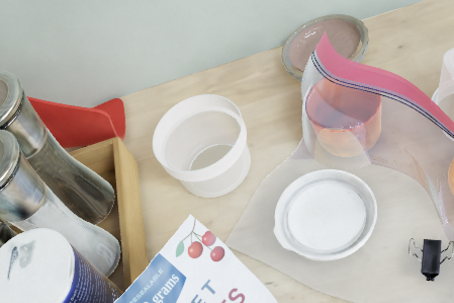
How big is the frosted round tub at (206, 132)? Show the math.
Real span ≈ 10.6 cm
Edges: (181, 101), (227, 193)
Apparent span = √((227 − 181)² + (193 − 101)²) = 103 px
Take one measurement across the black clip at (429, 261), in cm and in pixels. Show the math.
Real span ≈ 3.6 cm
Edges: (429, 280), (431, 239)
Apparent span = √((431 − 429)² + (280 − 239)²) = 41 px
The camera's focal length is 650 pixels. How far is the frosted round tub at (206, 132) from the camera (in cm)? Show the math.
Depth = focal length × real span ÷ apparent span = 650 × 10.6 ÷ 103 = 66.9 cm
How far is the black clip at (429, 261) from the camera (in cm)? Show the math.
Depth = focal length × real span ÷ apparent span = 650 × 3.6 ÷ 41 = 57.1 cm
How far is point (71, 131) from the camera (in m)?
0.700
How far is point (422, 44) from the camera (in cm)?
69.4
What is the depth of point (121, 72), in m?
0.765
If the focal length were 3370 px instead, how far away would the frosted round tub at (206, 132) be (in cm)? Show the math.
Depth = focal length × real span ÷ apparent span = 3370 × 10.6 ÷ 103 = 346.8 cm
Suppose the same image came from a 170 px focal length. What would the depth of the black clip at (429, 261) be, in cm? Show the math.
Depth = focal length × real span ÷ apparent span = 170 × 3.6 ÷ 41 = 14.9 cm
